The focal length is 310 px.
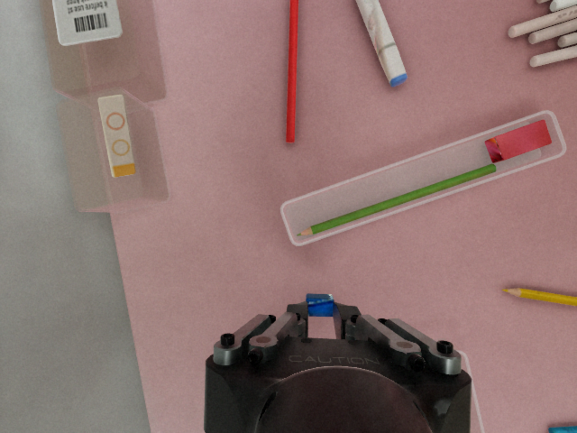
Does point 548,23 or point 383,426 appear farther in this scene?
point 548,23

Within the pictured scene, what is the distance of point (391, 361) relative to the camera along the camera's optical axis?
11.1cm

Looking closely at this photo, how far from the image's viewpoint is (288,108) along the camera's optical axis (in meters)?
0.263

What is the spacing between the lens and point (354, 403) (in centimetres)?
6.7

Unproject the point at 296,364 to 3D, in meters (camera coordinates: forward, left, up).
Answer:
(0.109, -0.003, -0.053)

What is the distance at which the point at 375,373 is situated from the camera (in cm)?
8.3

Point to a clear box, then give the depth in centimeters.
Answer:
(114, 152), 23.2 centimeters

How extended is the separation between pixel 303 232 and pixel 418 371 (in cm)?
16.4

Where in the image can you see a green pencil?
(441,187)

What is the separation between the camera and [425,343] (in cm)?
11.4

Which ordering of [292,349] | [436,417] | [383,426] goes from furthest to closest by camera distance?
[292,349] → [436,417] → [383,426]

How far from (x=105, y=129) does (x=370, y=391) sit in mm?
249

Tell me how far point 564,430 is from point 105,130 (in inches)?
17.26

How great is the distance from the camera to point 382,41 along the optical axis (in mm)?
251

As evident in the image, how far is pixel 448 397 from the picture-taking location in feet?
0.311

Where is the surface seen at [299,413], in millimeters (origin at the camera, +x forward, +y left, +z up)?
(68, -2, -43)

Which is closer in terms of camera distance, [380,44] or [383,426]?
[383,426]

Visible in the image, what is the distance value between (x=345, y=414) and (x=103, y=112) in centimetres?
25.7

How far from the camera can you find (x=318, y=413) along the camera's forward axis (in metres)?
0.065

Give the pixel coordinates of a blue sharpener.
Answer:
(323,308)
